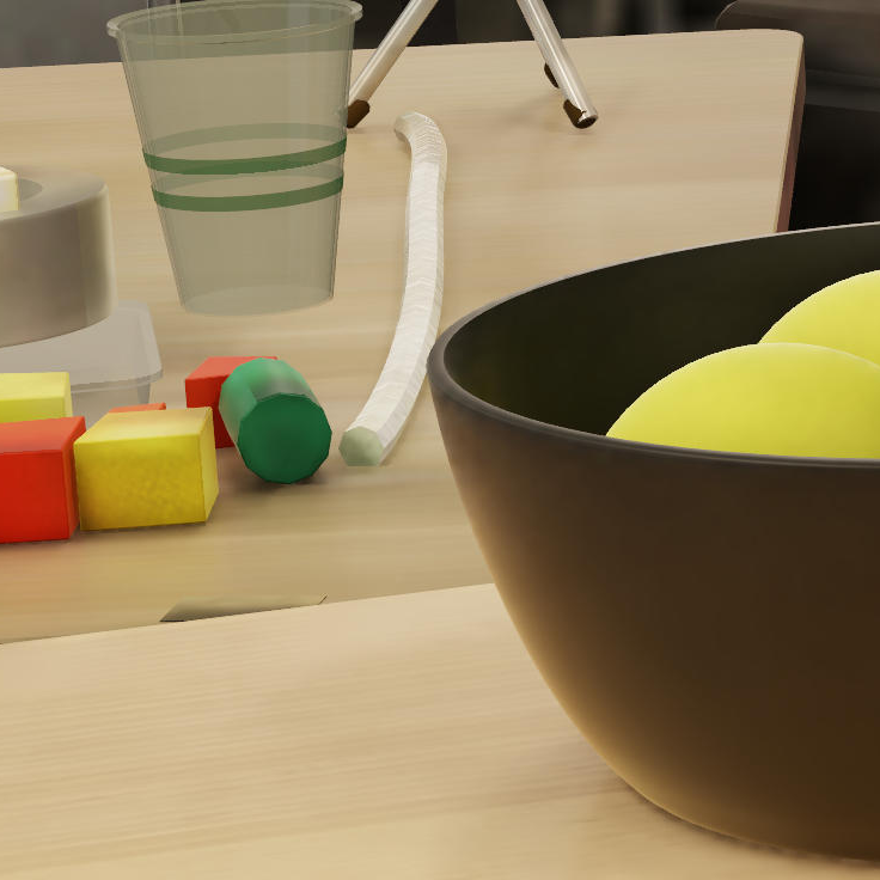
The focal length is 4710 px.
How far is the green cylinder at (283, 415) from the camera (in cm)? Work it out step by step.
Physical size ~ 3.2 cm
Edge pixels: (233, 441), (317, 399)
Size in the image = sqrt((317 - 233)**2 + (441 - 399)**2) = 94 px
Depth = focal length * physical size / size in the image = 4710 * 3.2 / 94 = 160.3 cm
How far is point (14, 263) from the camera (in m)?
1.692
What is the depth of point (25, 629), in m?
1.412
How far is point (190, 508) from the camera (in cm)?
152.4
